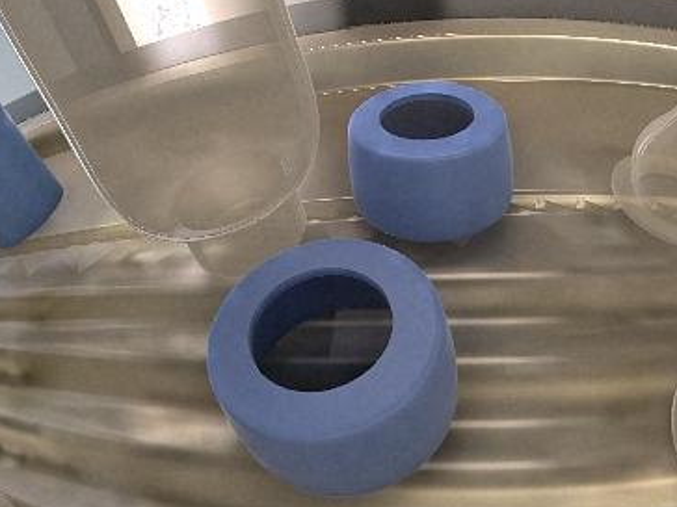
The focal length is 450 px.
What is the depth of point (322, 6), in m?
0.205
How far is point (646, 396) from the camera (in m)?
0.074
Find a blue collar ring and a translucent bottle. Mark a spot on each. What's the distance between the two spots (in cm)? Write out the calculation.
Blue collar ring: pixel (346, 342), depth ≈ 6.9 cm
Translucent bottle: pixel (181, 54), depth ≈ 6.0 cm
Gap across the image ≈ 5.1 cm
Depth gap = 6.9 - 6.0 = 0.9 cm
Total distance = √(gap across the image² + depth gap²) = √(5.1² + 0.9²) = 5.2 cm
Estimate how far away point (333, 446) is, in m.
0.060
